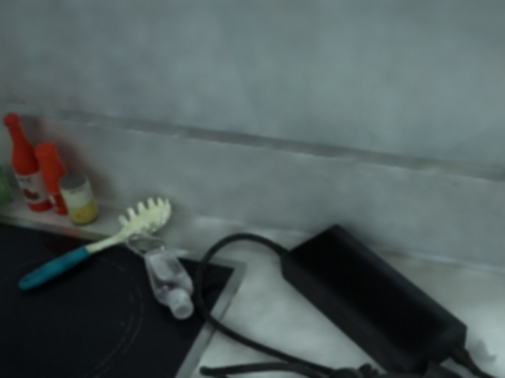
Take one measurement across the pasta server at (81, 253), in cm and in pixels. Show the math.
Real size ≈ 16.7 cm
Edge pixels: (22, 288), (169, 204)
Size in pixels = √((169 − 22)² + (288 − 204)²) = 169 px
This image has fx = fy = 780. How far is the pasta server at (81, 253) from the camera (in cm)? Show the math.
Depth = focal length × real size / size in pixels = 780 × 16.7 / 169 = 77.1 cm
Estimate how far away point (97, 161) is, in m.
0.790
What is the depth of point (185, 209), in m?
0.794
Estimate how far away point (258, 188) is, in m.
0.739
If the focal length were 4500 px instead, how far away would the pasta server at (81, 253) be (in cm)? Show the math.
Depth = focal length × real size / size in pixels = 4500 × 16.7 / 169 = 444.7 cm
